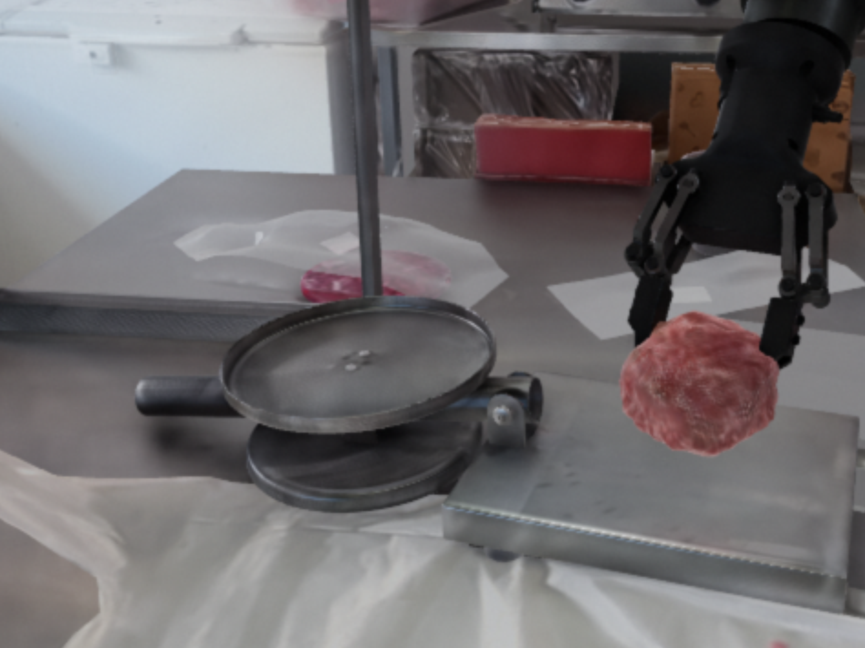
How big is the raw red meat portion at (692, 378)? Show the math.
Actual size ≈ 7.1 cm
Edge pixels: (638, 346), (768, 424)
Apparent size = √((768 - 638)² + (424 - 346)²) = 152 px
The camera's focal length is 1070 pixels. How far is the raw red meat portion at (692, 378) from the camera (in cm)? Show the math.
Depth = focal length × actual size / apparent size = 1070 × 7.1 / 152 = 50.0 cm
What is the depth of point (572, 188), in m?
1.132
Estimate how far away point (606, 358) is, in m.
0.772
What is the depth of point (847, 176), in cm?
117.5
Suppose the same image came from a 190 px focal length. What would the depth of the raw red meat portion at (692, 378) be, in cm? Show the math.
Depth = focal length × actual size / apparent size = 190 × 7.1 / 152 = 8.9 cm
